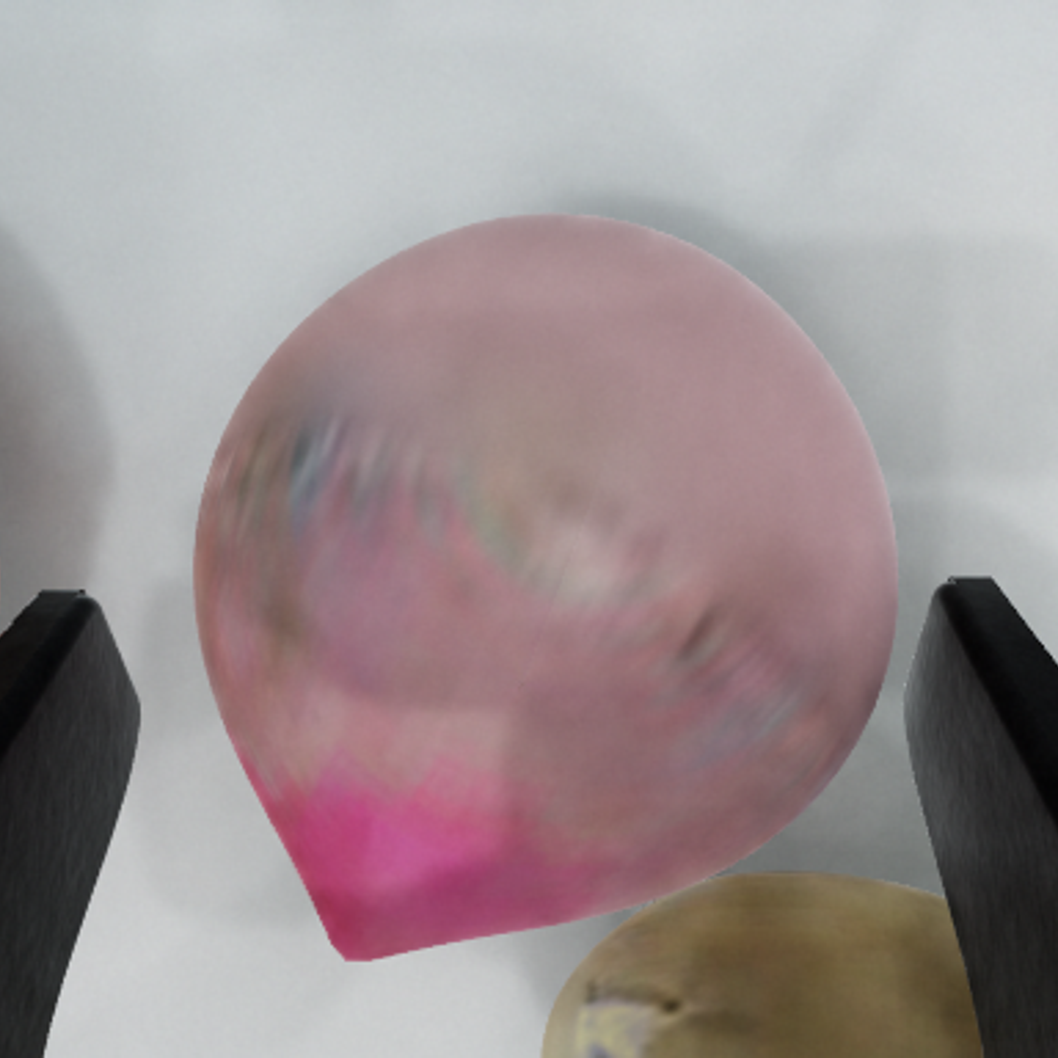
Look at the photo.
- How about the pink round food near 491,635, does it exceed 10 centimetres across?
- No
- the depth at the pink round food near 491,635? In centimetres, please.
- That's 9.5 centimetres.
